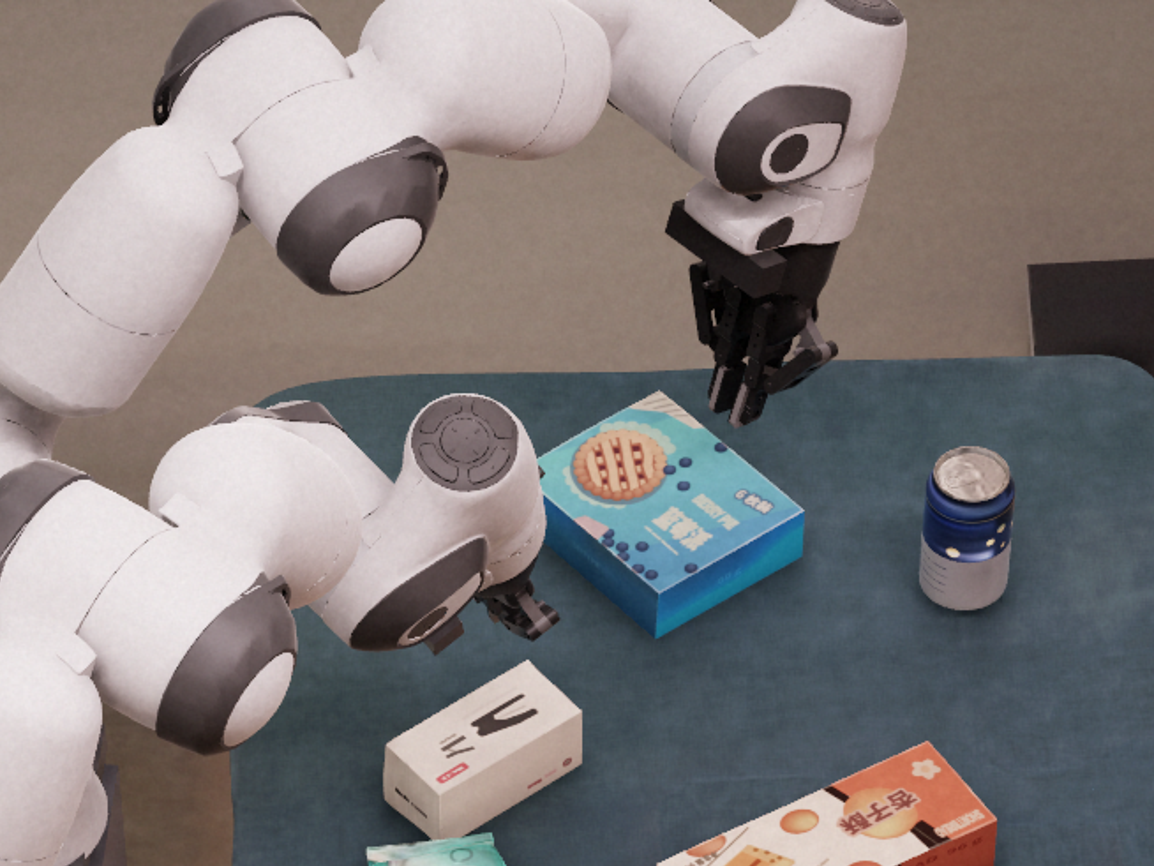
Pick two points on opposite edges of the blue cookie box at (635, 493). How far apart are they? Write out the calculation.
Real size ≈ 17.4 cm
Endpoints: (571, 437), (745, 588)
Apparent size = √((745 - 571)² + (588 - 437)²) = 230 px
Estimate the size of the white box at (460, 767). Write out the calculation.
Real size ≈ 14.4 cm
Endpoints: (394, 807), (570, 702)
Apparent size = √((570 - 394)² + (807 - 702)²) = 205 px
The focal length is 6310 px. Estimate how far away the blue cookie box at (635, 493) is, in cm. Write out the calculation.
Depth = focal length × real size / apparent size = 6310 × 17.4 / 230 = 477.4 cm
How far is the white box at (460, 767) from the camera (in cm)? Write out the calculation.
Depth = focal length × real size / apparent size = 6310 × 14.4 / 205 = 443.2 cm
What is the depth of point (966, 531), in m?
4.48
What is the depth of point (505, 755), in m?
4.40
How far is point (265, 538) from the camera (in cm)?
377.7
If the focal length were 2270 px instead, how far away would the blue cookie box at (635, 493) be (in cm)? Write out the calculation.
Depth = focal length × real size / apparent size = 2270 × 17.4 / 230 = 171.7 cm
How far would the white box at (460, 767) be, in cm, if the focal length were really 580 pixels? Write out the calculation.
Depth = focal length × real size / apparent size = 580 × 14.4 / 205 = 40.7 cm
